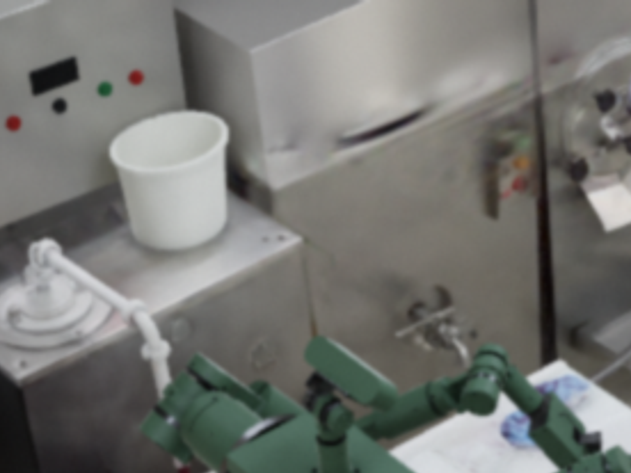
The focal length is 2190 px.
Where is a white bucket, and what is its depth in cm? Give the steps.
Pixel: (156, 174)
Opposite edges: (169, 112), (169, 249)
Span in the image = 249 - 112 = 137 px
True span ~ 27.7 cm
Distance from the camera = focal length * true span / span in the image = 2190 * 27.7 / 137 = 442.8 cm
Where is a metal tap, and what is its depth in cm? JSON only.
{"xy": [444, 327], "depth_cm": 467.6}
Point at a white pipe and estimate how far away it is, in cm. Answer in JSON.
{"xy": [136, 309], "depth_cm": 384.2}
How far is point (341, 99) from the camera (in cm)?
437.2
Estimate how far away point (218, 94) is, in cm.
435.9
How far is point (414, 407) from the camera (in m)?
3.50
